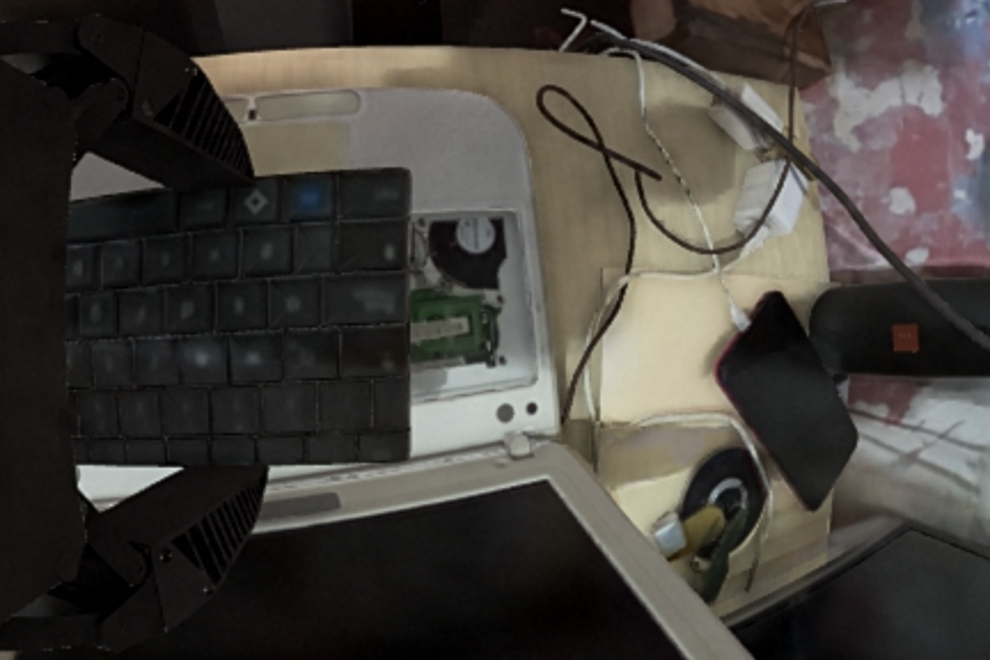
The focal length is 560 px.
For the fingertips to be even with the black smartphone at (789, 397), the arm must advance 202 millimetres.
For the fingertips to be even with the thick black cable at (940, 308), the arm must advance 63 millimetres.
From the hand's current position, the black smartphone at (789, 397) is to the right.
